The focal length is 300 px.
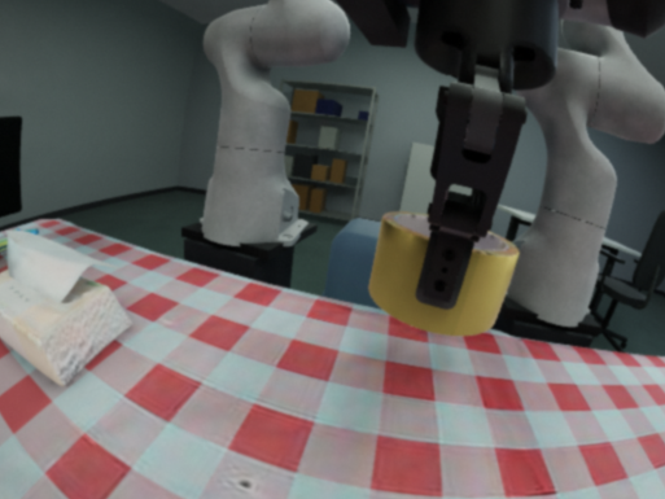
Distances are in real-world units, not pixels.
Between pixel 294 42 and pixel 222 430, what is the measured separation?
43.2 cm

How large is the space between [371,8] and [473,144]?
0.10 metres

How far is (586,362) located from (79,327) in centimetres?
48.2

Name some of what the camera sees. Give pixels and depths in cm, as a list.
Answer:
- tissue packet (27, 318): 12.3 cm
- office chair (16, 200): 81.3 cm

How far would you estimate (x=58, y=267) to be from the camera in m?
0.16

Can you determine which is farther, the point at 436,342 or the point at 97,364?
the point at 436,342

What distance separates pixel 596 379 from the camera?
0.20 meters

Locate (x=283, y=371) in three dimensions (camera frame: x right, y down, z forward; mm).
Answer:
(-37, 90, 206)

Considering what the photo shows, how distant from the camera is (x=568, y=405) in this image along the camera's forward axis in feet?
0.58

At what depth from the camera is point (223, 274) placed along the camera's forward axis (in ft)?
1.13

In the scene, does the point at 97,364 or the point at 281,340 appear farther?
the point at 281,340

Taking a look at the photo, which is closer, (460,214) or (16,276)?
(460,214)

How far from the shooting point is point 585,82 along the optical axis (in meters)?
0.24

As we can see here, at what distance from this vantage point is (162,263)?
0.34 meters

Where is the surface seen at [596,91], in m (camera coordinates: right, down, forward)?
(0.332, -0.205, 0.232)

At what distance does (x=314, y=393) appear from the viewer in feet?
0.62

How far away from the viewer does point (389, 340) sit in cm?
26.4

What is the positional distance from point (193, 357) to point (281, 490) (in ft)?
0.40
